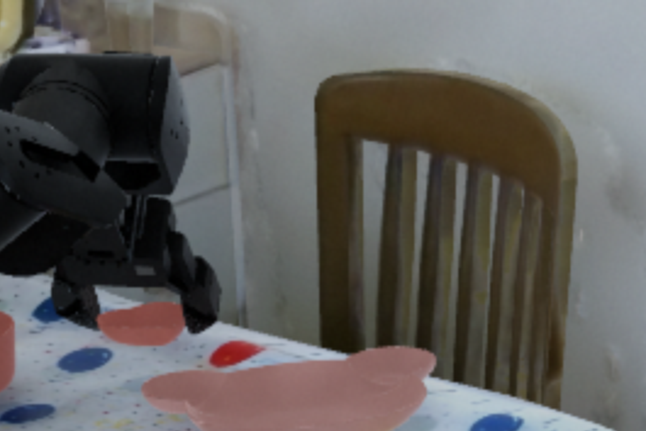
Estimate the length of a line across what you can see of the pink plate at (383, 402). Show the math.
Real span ≈ 18.5 cm
Edges: (190, 416), (426, 389)
Span in pixels = √((426 − 190)² + (416 − 389)²) = 238 px
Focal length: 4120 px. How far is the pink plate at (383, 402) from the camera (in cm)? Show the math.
Distance = focal length × real span / span in pixels = 4120 × 18.5 / 238 = 320.3 cm
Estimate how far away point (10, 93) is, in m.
2.93
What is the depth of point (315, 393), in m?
3.27
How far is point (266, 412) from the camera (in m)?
3.25
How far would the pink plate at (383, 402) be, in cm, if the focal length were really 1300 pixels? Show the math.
Distance = focal length × real span / span in pixels = 1300 × 18.5 / 238 = 101.1 cm
